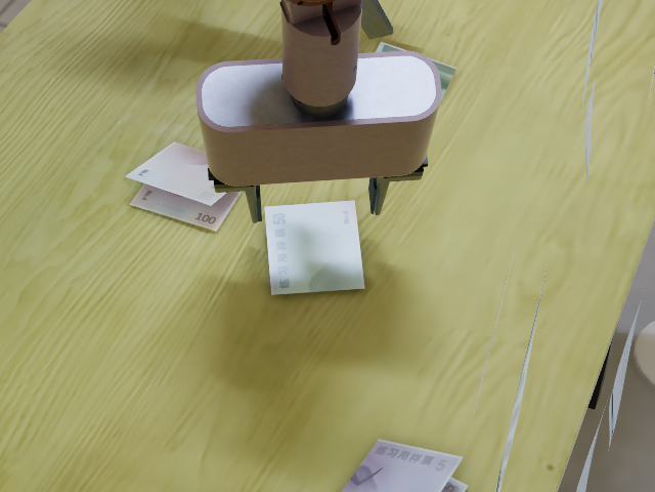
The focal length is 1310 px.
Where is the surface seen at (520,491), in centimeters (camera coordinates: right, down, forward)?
(12.3, 15.7, 84.0)

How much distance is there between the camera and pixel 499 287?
3.130 feet

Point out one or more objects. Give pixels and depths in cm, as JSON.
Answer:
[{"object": "pink banknote", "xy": [185, 182], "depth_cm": 99.8}, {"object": "light green banknote", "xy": [331, 239], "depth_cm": 96.9}]

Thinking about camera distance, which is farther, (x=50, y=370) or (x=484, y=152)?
(x=484, y=152)

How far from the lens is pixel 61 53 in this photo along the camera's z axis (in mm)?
1134

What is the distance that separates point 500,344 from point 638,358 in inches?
38.08

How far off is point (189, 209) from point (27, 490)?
26.1cm

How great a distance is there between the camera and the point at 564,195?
3.334 feet

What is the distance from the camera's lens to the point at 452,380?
898 millimetres

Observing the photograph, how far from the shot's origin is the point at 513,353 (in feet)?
2.998

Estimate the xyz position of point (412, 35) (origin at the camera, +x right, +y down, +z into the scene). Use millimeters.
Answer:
(75, -184, 1148)

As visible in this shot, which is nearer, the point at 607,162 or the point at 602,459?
the point at 607,162

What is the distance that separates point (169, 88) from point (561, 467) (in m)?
0.469

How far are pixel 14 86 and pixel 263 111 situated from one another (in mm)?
395

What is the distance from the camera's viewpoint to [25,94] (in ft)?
3.604

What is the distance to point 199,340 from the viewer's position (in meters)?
0.923

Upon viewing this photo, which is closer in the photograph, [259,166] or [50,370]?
[259,166]

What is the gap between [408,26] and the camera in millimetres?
1157
